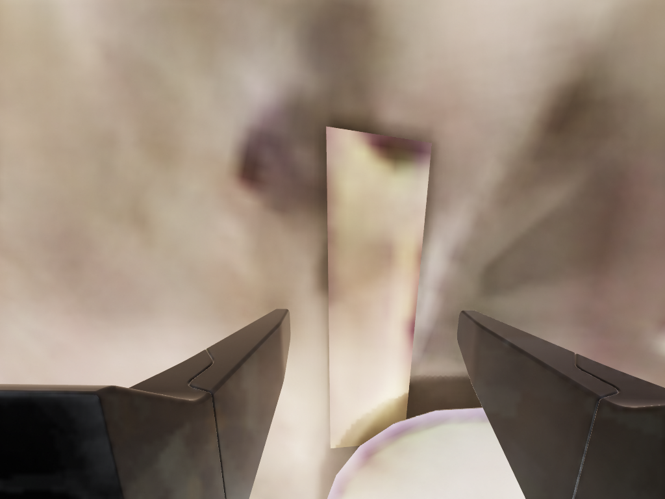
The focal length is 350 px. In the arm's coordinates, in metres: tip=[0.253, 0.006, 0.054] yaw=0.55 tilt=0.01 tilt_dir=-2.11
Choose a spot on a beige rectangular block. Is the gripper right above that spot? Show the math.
Beige rectangular block: at (365, 242)
Where the gripper would land: (371, 314)
Gap right in the picture ≈ -0.002 m
Gap up in the picture ≈ 0.025 m
Picture right, in the arm's axes = (cos(yaw), sin(yaw)) = (cos(0.55), sin(0.55)) = (0.853, 0.523)
Picture up, in the arm's axes = (-sin(yaw), cos(yaw)) = (-0.523, 0.853)
Move = gap right * picture right + gap up * picture up = -0.002 * (0.853, 0.523) + 0.025 * (-0.523, 0.853) = (-0.015, 0.020) m
Target = tip + move = (0.253, 0.006) + (-0.015, 0.020) = (0.238, 0.026) m
Length of the move = sqrt((-0.015)^2 + 0.020^2) = 0.025 m
Lined up (within 0.02 m)? 0.025 >= 0.02, so no
